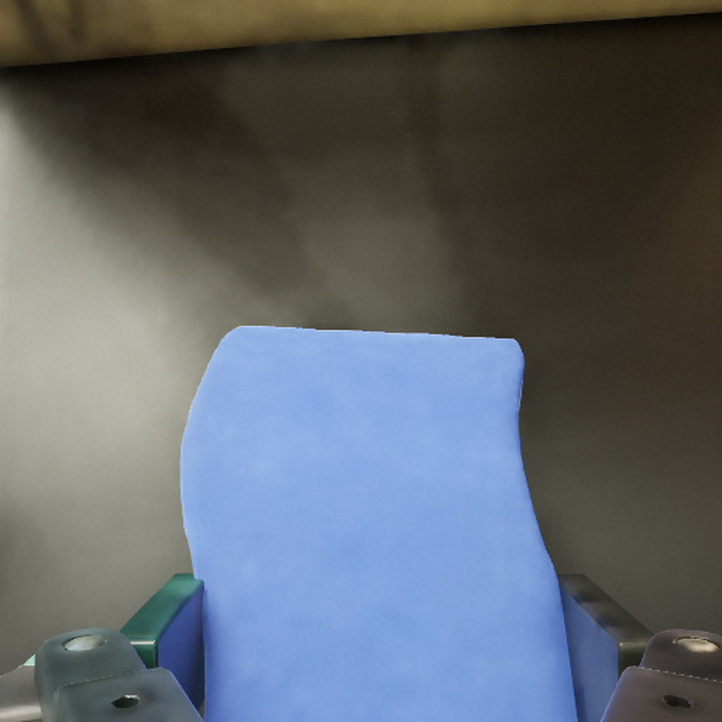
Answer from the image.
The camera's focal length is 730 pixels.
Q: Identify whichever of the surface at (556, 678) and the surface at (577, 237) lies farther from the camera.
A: The surface at (577, 237)
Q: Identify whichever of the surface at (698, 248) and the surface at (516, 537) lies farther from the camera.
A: The surface at (698, 248)
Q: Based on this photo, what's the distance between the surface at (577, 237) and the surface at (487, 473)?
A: 13.2 cm
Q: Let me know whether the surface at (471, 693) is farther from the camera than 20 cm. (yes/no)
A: No
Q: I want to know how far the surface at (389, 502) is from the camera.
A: 13.8 cm
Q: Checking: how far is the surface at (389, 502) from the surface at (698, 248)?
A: 16.4 cm
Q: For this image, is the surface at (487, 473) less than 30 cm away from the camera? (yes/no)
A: Yes
